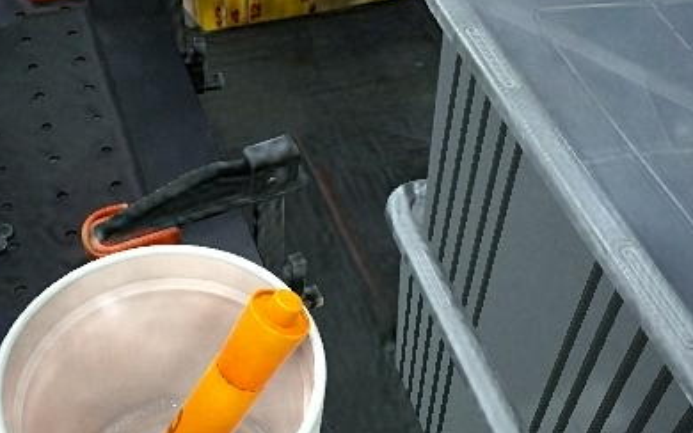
(1) please estimate depth for the orange marker at (221, 412)
A: 16.2 inches
B: 6.0 inches
C: 9.8 inches
Solution: C
(2) how far apart the spot at (153, 236) and the orange marker at (221, 412)
A: 6.2 inches
B: 12.5 inches
C: 25.2 inches
D: 51.0 inches
Solution: A
(3) Which of these is closer to the viewer: the spot at (50, 96) or the spot at (359, 61)?
A: the spot at (359, 61)
B: the spot at (50, 96)
Solution: B
(4) camera to the spot at (41, 371) distance pls
A: 10.0 inches
B: 17.5 inches
Solution: A
